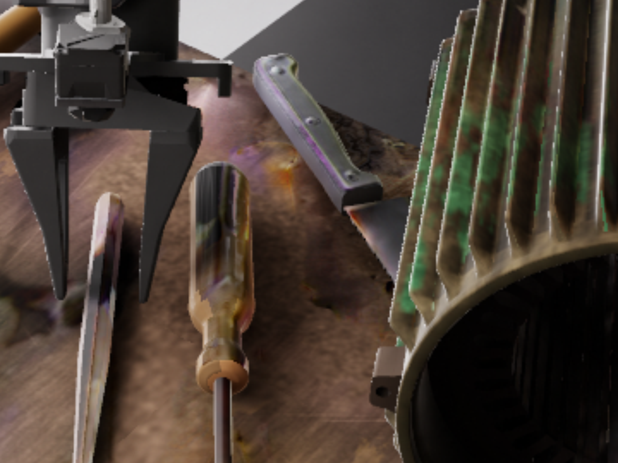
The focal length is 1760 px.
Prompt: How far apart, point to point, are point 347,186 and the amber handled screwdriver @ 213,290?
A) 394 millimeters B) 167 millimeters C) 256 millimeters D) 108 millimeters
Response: D) 108 millimeters

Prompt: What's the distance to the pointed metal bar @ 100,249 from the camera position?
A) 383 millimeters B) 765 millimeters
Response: B) 765 millimeters

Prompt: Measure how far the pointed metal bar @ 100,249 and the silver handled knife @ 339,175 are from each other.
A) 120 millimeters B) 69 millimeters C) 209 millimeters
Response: A) 120 millimeters

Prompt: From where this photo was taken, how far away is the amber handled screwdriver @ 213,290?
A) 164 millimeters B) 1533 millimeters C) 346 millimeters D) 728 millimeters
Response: D) 728 millimeters

